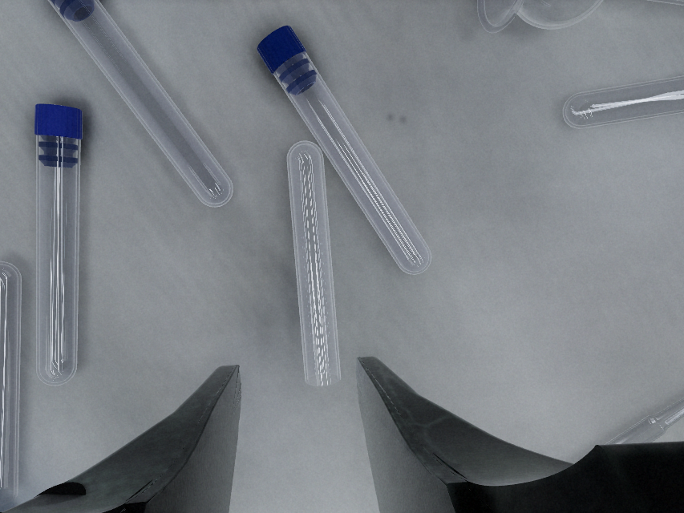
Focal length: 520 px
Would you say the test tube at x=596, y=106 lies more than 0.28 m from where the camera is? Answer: No.
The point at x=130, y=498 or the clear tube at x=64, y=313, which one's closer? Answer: The point at x=130, y=498.
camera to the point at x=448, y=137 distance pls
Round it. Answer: 0.17 m.
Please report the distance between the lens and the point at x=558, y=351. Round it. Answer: 0.19 m.
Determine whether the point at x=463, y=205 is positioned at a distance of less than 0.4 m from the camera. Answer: Yes.
